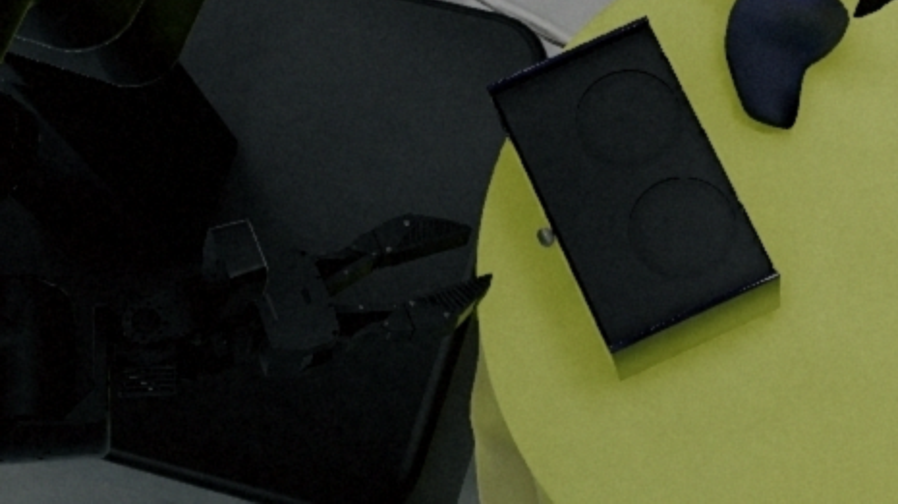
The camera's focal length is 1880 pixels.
The black box @ x=678, y=219 measures 0.16 m across.
From one end to the other, the black box @ x=678, y=219 is roughly 0.26 m.
